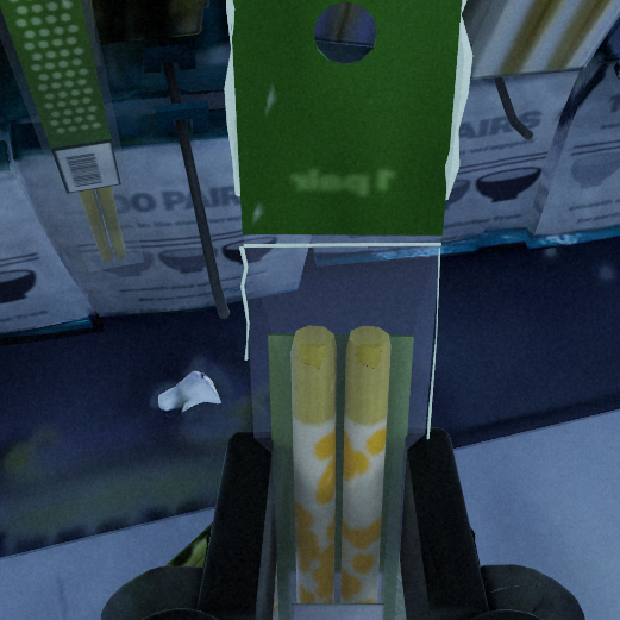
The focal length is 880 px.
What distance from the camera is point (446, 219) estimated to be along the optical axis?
0.734m

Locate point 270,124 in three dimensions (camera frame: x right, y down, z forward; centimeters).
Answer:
(-0.4, -2.1, 9.7)

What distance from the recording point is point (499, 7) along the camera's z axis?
373 millimetres

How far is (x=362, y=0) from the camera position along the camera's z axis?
90 millimetres

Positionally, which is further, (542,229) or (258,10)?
(542,229)

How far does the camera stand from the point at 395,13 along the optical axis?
9.0 centimetres

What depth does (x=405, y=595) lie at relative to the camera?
12.4 centimetres

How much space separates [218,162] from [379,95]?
420mm

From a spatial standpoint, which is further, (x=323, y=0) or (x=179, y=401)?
(x=179, y=401)

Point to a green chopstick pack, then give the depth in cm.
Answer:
(340,418), 11.4 cm

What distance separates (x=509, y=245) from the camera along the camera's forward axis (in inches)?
32.92

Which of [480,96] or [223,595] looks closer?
[223,595]

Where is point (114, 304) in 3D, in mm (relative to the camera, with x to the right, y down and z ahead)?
(-153, -5, 694)

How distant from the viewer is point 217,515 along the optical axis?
0.111 metres

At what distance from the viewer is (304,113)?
97 millimetres

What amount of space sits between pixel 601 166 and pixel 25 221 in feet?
1.371

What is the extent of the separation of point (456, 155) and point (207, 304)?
0.633 meters
